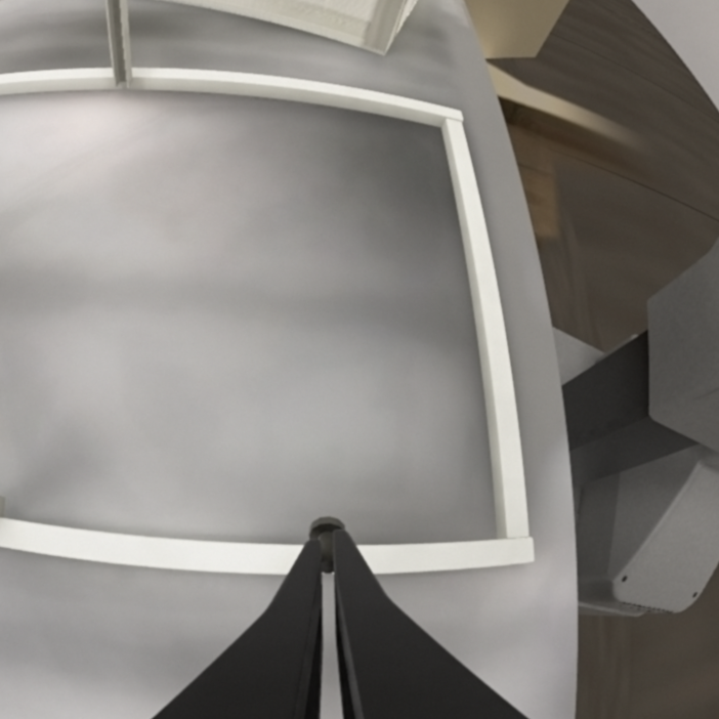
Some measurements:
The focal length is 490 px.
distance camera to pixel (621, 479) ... 68 centimeters
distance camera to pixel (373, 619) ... 6 centimeters
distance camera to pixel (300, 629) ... 7 centimeters
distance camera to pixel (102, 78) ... 25 centimeters
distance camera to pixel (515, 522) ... 20 centimeters
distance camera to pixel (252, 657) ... 6 centimeters
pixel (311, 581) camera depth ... 8 centimeters
